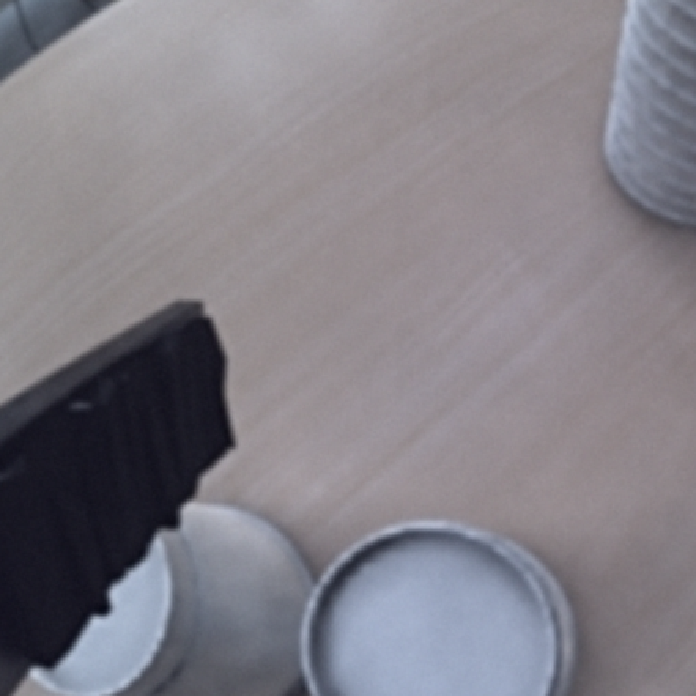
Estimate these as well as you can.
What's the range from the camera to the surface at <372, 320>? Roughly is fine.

The camera is separated from the surface at <372, 320> by 29 centimeters.

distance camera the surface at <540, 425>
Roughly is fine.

From where the picture was taken, the surface at <540, 425> is about 25 centimeters away.

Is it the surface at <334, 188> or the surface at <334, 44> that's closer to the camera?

In the depth comparison of the surface at <334, 188> and the surface at <334, 44>, the closer one is the surface at <334, 188>.

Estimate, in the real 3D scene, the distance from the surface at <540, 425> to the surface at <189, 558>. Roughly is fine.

The surface at <540, 425> and the surface at <189, 558> are 14 centimeters apart.

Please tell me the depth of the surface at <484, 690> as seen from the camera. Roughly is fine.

Relative to the camera, the surface at <484, 690> sits at a depth of 14 centimeters.

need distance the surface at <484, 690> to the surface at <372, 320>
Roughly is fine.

distance from the surface at <484, 690> to the surface at <372, 320> is roughly 17 centimeters

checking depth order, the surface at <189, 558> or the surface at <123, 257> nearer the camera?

For the surface at <189, 558> versus the surface at <123, 257>, closer to the camera is the surface at <189, 558>.

